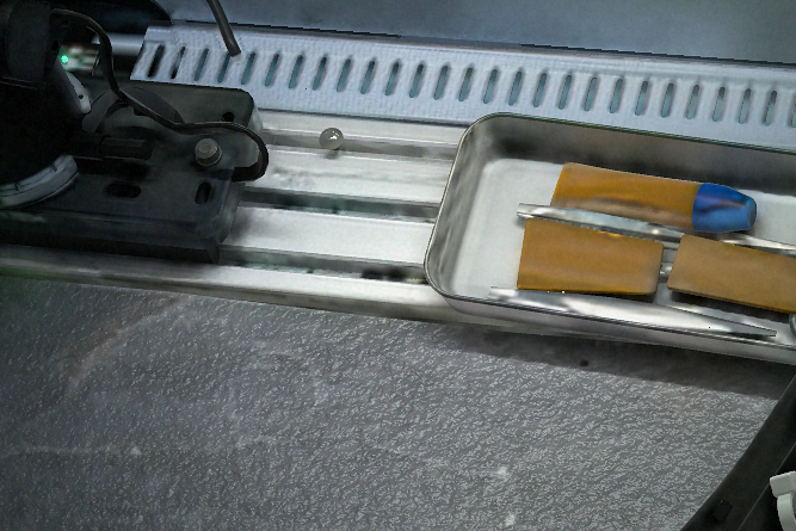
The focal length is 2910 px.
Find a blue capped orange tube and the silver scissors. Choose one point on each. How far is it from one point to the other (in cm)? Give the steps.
Blue capped orange tube: at (739, 210), depth ~ 115.2 cm
Silver scissors: at (794, 327), depth ~ 113.7 cm
Gap in the image plane ~ 5.0 cm
Depth gap = 115.2 - 113.7 = 1.5 cm
Distance = sqrt(gap in the image plane**2 + depth gap**2) = sqrt(5.0**2 + 1.5**2) = 5.2 cm
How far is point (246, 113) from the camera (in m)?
1.22
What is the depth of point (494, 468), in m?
1.14
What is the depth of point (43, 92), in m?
1.19
